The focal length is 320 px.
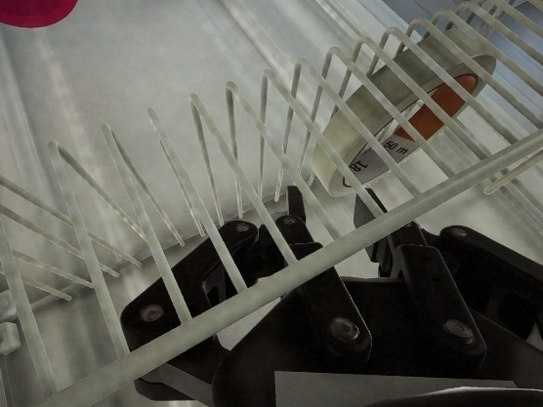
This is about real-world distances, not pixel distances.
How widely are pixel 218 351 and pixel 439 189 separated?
69mm

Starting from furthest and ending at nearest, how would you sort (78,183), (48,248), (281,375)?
(78,183) > (48,248) > (281,375)

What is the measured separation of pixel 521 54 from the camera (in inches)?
28.81

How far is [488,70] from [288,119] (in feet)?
0.337

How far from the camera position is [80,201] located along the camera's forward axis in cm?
21.0

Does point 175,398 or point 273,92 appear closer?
point 175,398

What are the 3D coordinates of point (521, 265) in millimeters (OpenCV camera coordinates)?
(79, 20, 101)

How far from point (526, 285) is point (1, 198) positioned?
26.8cm

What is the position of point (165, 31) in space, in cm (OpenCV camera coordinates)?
(-9.6, -15.6, 28.5)

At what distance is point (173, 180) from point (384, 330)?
17.5 centimetres

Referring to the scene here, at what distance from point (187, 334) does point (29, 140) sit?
9.45 inches

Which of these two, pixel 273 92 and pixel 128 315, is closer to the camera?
pixel 128 315

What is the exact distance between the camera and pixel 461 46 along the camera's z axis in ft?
0.431

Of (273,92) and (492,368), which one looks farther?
(273,92)

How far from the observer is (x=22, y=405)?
151 millimetres

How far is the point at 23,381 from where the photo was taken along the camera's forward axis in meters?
0.155

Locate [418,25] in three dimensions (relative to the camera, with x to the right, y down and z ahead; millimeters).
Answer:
(358, -434, 776)

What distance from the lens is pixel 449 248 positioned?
11.7cm

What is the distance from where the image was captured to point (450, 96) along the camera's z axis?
0.182 m

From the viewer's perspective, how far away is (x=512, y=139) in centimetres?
9.6

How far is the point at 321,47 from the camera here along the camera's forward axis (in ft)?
0.944

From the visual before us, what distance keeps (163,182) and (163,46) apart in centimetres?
13.9

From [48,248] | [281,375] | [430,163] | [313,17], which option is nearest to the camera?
[281,375]
